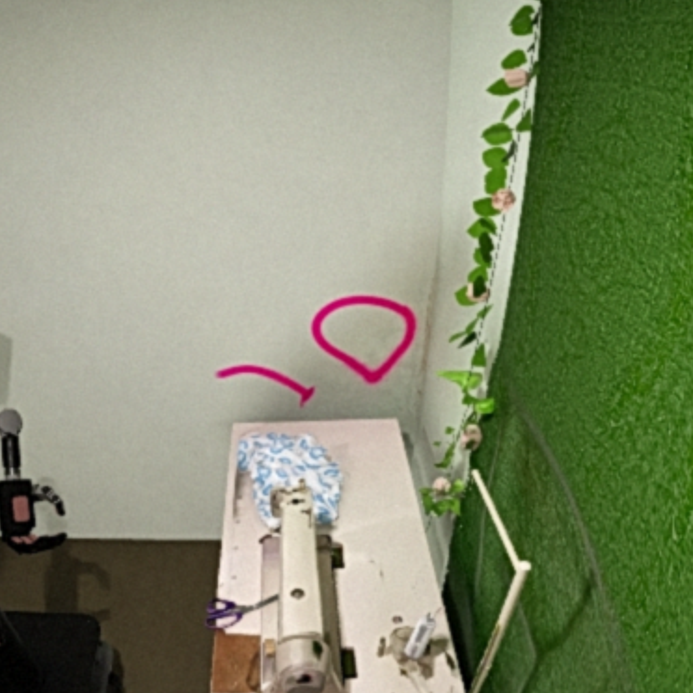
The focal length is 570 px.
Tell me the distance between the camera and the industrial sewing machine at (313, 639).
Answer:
~92.8 centimetres
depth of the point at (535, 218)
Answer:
~104.3 centimetres
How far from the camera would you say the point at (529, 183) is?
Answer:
~106.7 centimetres
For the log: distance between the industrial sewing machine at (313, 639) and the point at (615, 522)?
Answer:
~57.9 centimetres
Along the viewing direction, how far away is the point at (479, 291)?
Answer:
~118.5 centimetres
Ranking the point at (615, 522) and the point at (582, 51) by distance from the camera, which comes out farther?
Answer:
the point at (582, 51)
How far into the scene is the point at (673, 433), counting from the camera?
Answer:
~58.4 centimetres
